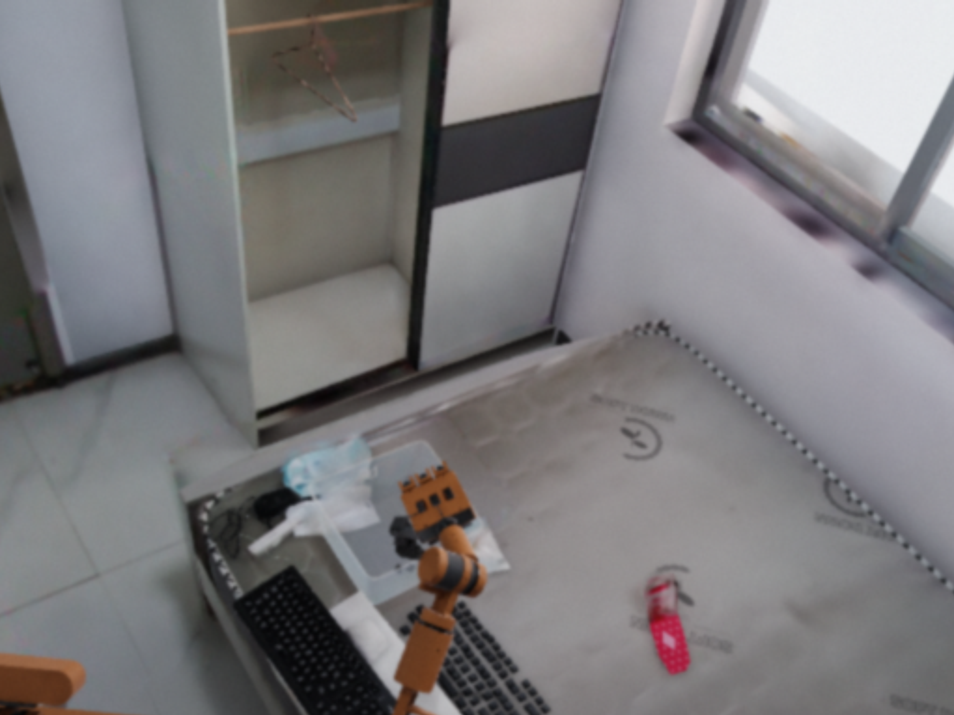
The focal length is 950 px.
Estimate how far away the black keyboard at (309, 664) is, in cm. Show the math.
Real span ~ 14.4 cm
Opposite edges: (285, 681), (349, 637)
Span in pixels = sqrt((349 - 285)**2 + (681 - 637)**2) = 78 px
Distance = focal length * real span / span in pixels = 950 * 14.4 / 78 = 175.4 cm
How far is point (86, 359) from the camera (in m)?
3.000
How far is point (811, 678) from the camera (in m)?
2.095
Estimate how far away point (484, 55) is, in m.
2.409
